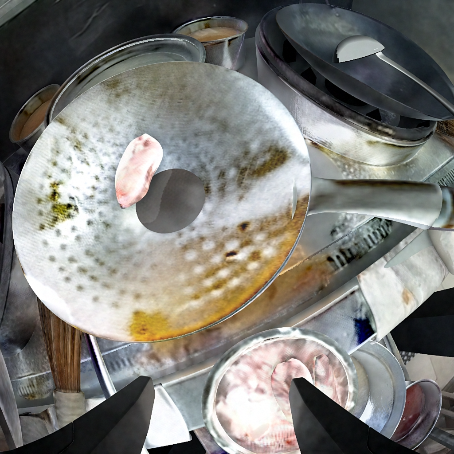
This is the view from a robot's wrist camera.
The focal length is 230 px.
In the pointing direction, the distance still to close between the jaws and the white cloth located at 417,281 is 17.9 centimetres.
Distance from the claw tips to the perforated skimmer located at 72,213 is estimated at 18.4 centimetres.
Pointing the fingers straight at point 255,443 calls for a shift of 3.2 centimetres to the right and 18.5 centimetres down.
Seen from the wrist camera, point 200,176 sits off the gripper axis vertically, at 8.8 centimetres up.
Along where the gripper points, the separation between its tips and point 200,176 is 14.2 centimetres.
The sideways correction needed to align the end effector with point 382,361 is 28.3 centimetres to the right.
The remaining forward travel before the fingers are even with point 382,361 is 21.9 centimetres.
The left-right offset of the white cloth located at 417,281 with respect to the end effector is 27.5 centimetres to the right.
